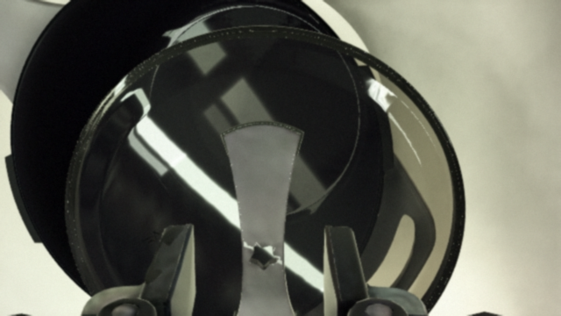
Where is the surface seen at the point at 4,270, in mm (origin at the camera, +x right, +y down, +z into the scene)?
(-131, 54, 304)

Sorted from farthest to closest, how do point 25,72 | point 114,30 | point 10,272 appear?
point 10,272 > point 114,30 > point 25,72

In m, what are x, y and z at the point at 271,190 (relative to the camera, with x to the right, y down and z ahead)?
(-0.002, 0.008, 0.162)

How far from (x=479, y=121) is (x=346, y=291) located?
0.439 feet

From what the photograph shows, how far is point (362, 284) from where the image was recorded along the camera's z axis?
5.43 inches

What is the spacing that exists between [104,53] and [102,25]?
0.064 feet

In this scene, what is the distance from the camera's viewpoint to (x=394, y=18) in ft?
0.80

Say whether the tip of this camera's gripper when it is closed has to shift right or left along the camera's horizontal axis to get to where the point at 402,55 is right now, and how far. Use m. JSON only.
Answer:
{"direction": "right", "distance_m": 0.052}

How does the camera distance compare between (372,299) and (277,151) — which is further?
(277,151)

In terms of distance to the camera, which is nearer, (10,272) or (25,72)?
(25,72)

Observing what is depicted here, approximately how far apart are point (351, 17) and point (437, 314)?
12.7 cm

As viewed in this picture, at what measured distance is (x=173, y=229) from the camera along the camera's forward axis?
16.1 centimetres

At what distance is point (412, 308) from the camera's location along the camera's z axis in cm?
13.4

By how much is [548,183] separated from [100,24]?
0.17m

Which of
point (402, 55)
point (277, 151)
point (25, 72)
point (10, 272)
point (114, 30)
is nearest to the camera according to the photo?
point (277, 151)

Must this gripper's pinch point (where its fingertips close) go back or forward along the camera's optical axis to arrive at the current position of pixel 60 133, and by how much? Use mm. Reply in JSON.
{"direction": "forward", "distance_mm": 49}

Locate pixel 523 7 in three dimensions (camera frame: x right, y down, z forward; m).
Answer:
(0.089, -0.055, 0.234)

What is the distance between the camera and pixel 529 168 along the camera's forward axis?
246 millimetres

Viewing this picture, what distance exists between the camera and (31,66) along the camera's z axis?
190mm

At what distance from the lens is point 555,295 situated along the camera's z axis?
25.6cm

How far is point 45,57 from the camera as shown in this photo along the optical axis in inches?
7.66

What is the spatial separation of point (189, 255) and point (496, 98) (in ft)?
0.47

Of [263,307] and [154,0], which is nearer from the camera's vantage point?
[263,307]

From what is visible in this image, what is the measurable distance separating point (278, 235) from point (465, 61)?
11.9 cm

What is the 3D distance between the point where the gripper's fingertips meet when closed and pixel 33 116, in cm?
8.9

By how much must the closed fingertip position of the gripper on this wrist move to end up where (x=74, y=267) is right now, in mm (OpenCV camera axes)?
(-60, 9, 35)

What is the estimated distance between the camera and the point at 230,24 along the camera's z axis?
0.834ft
